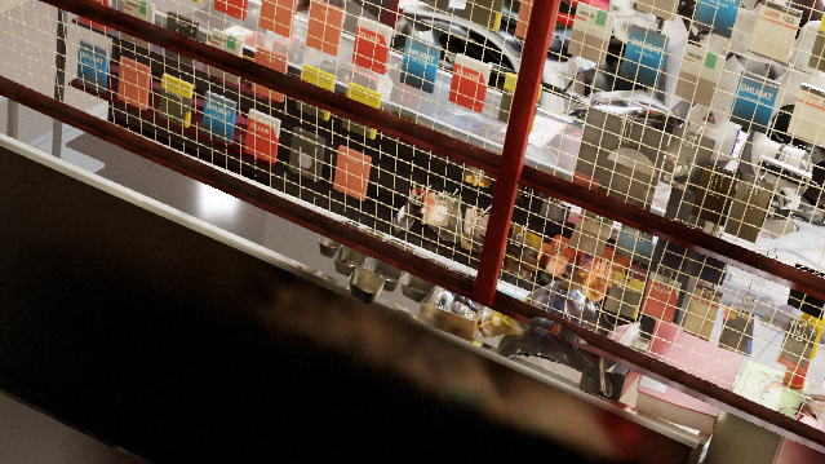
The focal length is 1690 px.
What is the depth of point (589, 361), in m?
4.171
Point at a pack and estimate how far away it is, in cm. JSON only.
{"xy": [635, 299], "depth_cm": 407.9}
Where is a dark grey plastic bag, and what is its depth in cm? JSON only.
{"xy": [537, 341], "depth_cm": 421.5}
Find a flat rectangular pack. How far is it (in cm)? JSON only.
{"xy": [643, 175], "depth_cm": 392.1}
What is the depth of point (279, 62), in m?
4.249
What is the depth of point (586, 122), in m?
3.927
